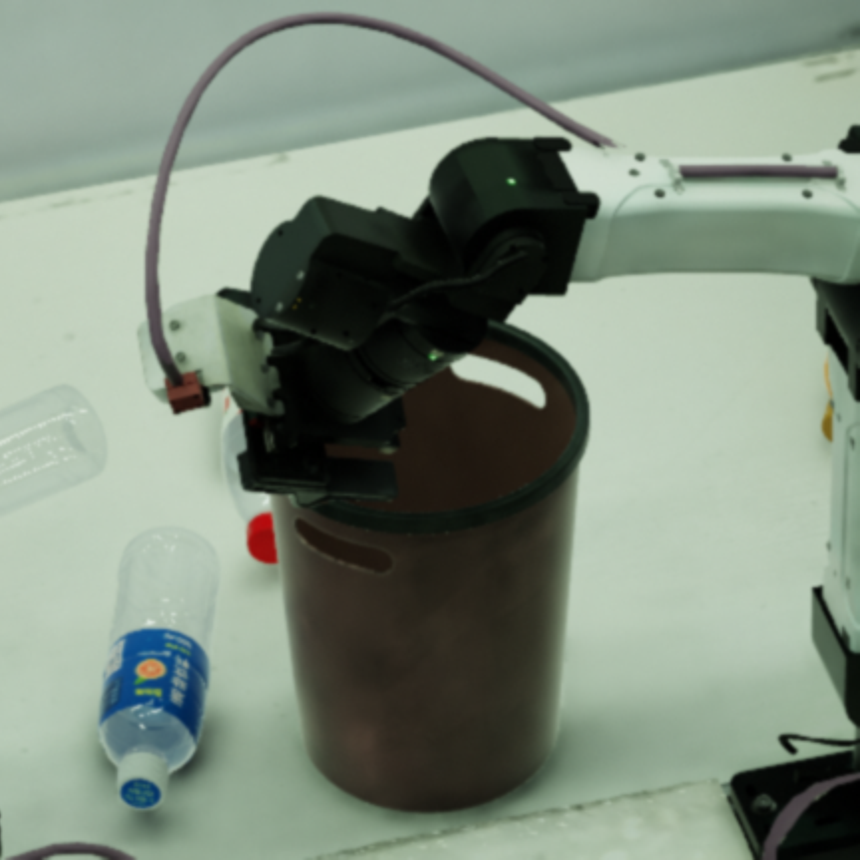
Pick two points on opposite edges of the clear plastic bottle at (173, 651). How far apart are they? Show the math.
Actual span ≈ 6.6 cm
Opposite edges: (107, 643), (210, 656)
Span in pixels = √((210 - 107)² + (656 - 643)²) = 104 px
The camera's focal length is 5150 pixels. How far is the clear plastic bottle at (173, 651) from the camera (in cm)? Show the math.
Depth = focal length · actual span / span in pixels = 5150 · 6.6 / 104 = 326.8 cm
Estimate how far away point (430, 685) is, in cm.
305.6
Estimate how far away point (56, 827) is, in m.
3.148
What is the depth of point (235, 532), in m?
3.349
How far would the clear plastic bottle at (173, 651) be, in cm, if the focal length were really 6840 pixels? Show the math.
Depth = focal length · actual span / span in pixels = 6840 · 6.6 / 104 = 434.1 cm
